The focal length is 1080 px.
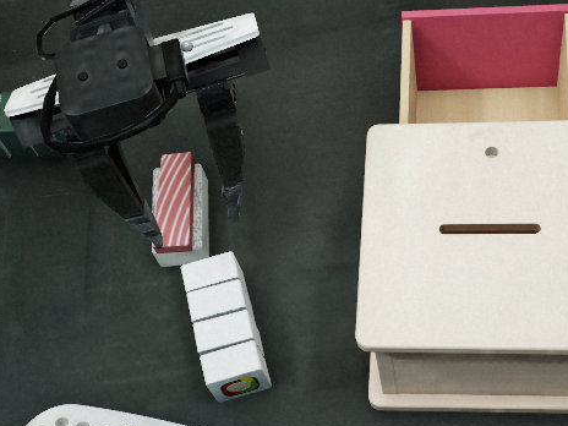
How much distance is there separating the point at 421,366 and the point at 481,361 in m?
0.04

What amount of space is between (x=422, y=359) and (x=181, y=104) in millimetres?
315

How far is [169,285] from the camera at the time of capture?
2.511 feet

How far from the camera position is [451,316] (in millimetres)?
601

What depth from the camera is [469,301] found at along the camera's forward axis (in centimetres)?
60.4

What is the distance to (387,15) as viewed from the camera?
33.52 inches

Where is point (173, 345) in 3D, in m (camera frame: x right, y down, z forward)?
(-0.076, 0.092, 0.742)

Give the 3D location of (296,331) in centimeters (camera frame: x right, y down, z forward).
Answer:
(0.9, 8.1, 73.3)

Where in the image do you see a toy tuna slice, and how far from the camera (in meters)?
[173,200], 0.759 meters

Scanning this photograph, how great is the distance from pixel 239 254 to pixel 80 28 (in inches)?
10.06

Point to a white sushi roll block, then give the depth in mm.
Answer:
[218,265], 724 mm

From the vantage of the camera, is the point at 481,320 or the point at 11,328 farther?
the point at 11,328

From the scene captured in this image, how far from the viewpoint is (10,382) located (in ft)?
2.46

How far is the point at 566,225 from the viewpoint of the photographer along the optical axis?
0.62 m

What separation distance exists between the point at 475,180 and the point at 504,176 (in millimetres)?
17

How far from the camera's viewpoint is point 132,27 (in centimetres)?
54.0

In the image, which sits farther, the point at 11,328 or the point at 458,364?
the point at 11,328

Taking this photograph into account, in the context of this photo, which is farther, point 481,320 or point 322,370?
point 322,370

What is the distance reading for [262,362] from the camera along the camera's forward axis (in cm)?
70.0

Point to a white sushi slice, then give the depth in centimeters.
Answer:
(246,328), 69.7 centimeters
